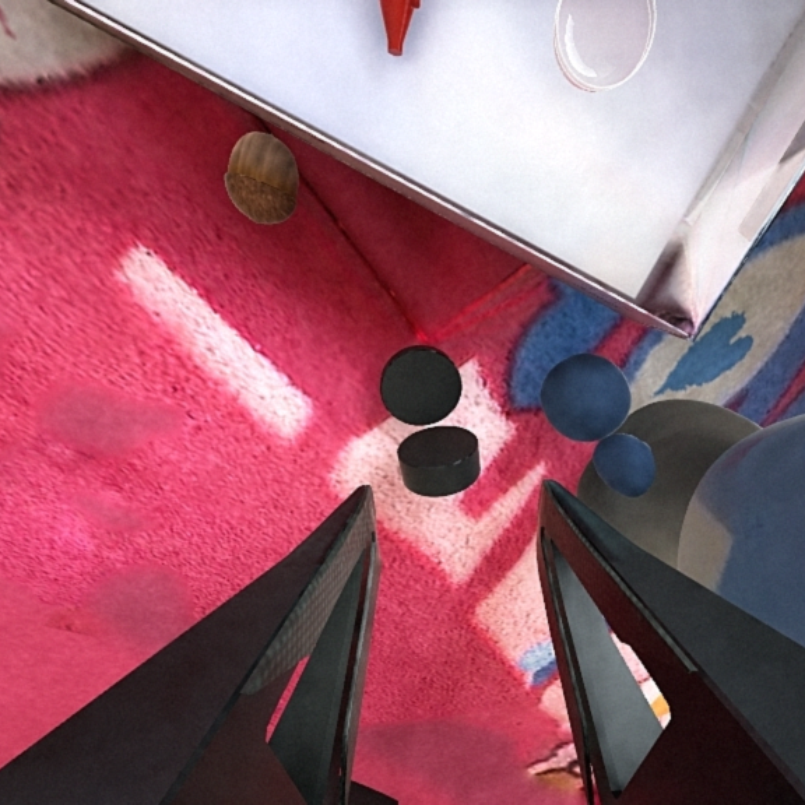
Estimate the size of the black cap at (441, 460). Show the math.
Actual size ≈ 3.0 cm
Edge pixels: (399, 469), (479, 453)
Size in the image = √((479 − 399)² + (469 − 453)²) = 82 px
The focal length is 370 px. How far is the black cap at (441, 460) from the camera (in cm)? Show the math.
Depth = focal length × actual size ÷ size in the image = 370 × 3.0 ÷ 82 = 13.5 cm
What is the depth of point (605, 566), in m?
0.061
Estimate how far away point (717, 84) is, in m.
0.123
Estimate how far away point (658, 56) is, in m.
0.117
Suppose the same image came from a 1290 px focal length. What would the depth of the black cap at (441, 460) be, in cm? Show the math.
Depth = focal length × actual size ÷ size in the image = 1290 × 3.0 ÷ 82 = 47.2 cm
